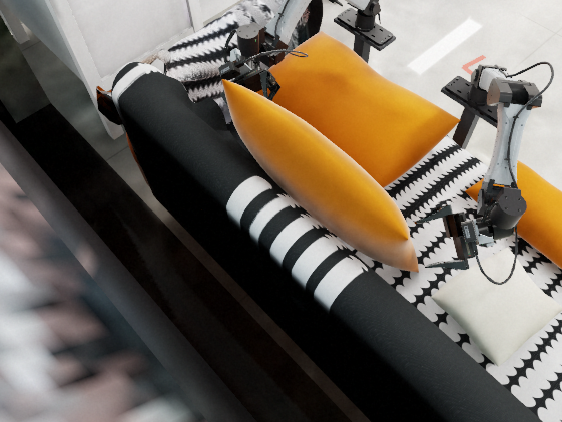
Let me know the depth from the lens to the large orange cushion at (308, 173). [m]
1.06 metres

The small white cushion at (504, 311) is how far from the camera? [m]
1.16 metres

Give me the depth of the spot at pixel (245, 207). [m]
1.11 metres

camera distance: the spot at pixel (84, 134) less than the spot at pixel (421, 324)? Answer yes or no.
no

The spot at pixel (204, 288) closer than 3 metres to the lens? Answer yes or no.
yes

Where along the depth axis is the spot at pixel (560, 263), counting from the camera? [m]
1.25 metres

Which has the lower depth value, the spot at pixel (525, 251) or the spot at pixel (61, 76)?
the spot at pixel (525, 251)

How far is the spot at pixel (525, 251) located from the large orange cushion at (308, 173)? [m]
0.65 metres

